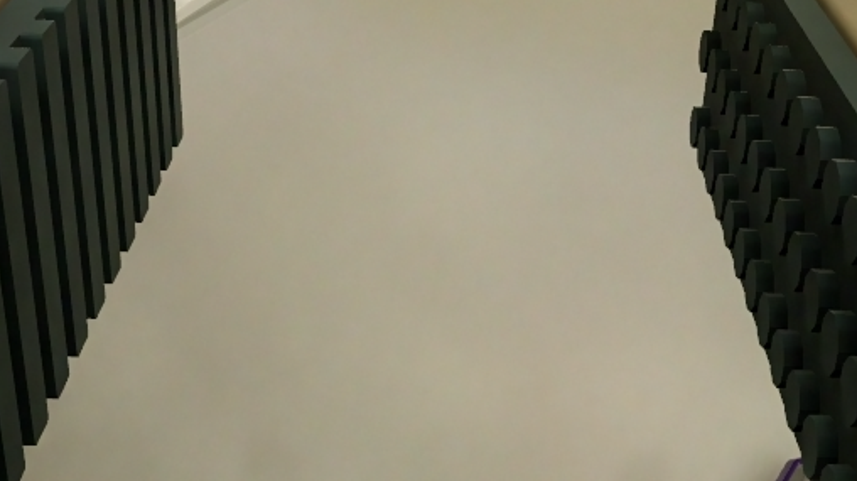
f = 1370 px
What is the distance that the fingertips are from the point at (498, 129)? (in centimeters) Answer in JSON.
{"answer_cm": 9.5}
